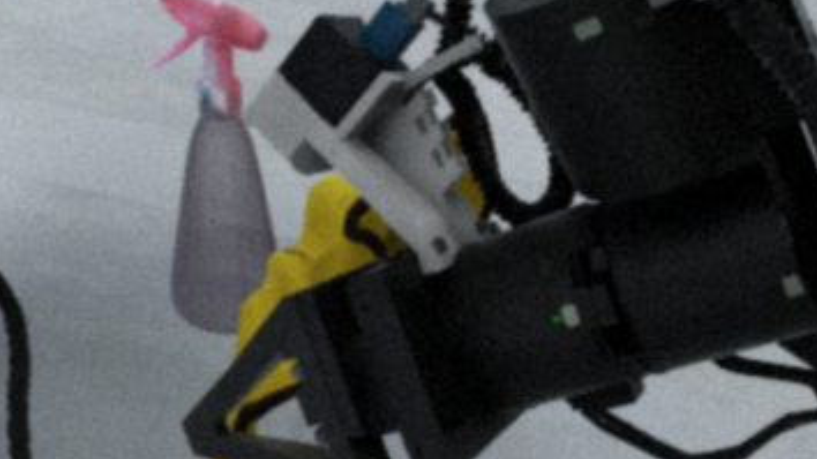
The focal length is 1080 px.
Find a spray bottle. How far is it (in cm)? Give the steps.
Position in the image: (229, 241)
Endpoints: (177, 219), (274, 232)
Size in the image = √((274 − 177)² + (232 − 219)²) = 98 px
True size ≈ 7.1 cm
Depth = focal length × true size ÷ size in the image = 1080 × 7.1 ÷ 98 = 78.2 cm
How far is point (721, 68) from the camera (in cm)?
26.7
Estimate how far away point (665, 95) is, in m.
0.265
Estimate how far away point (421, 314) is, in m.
0.324
